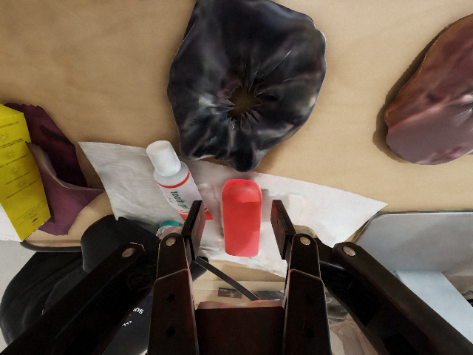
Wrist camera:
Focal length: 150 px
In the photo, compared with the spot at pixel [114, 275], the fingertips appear higher.
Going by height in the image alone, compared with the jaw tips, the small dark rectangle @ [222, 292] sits lower.
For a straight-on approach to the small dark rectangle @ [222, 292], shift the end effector 0.03 m to the left and 0.24 m down.
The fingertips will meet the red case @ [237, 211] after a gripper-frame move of 0.00 m to the left, 0.01 m down and 0.01 m forward.
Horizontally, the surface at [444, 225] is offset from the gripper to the right.
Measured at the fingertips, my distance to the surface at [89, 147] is 0.12 m.
